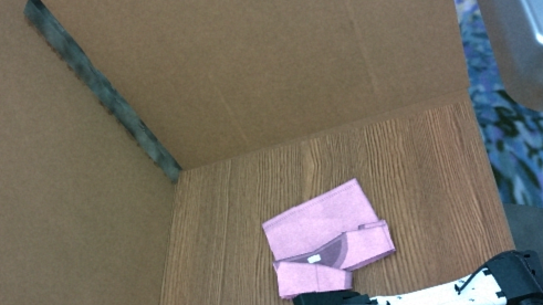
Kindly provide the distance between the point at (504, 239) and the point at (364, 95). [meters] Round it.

0.5 m

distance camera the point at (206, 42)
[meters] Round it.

1.2 m

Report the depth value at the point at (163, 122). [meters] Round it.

1.4 m

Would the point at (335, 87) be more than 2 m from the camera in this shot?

no

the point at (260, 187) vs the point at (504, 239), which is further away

the point at (260, 187)

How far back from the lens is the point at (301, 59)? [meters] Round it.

1.3 m

